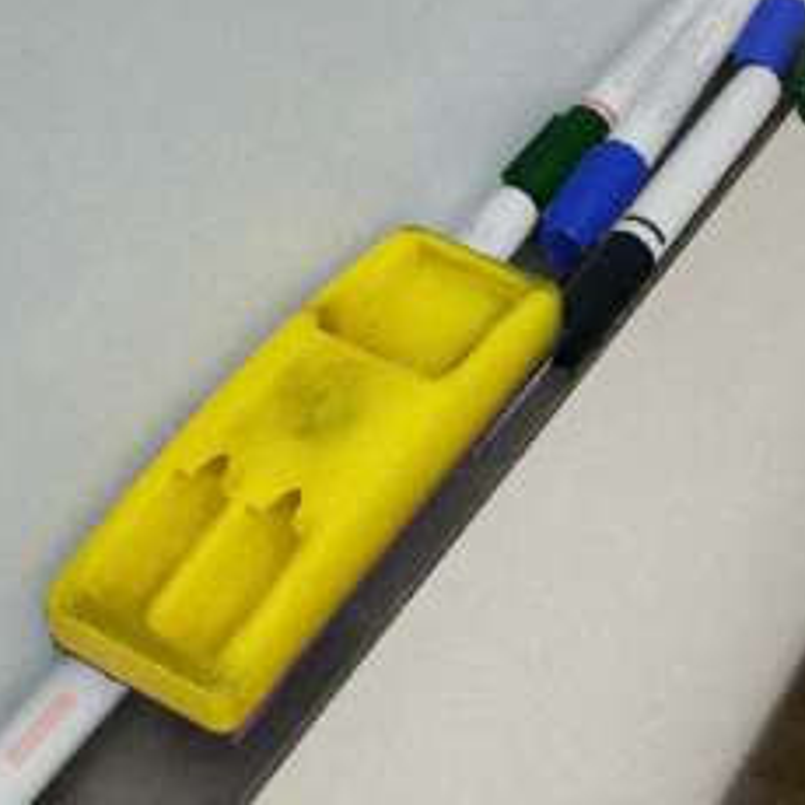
Q1. How wide is the yellow eraser at [173, 624], so I know how far to open the claw? Answer in a sentence.
A1. I'd put it at 2.2 in.

Q2. What depth would a depth sensor at the camera report for the yellow eraser at [173, 624]? Answer in a sentence.
A2. That's 15.6 in.

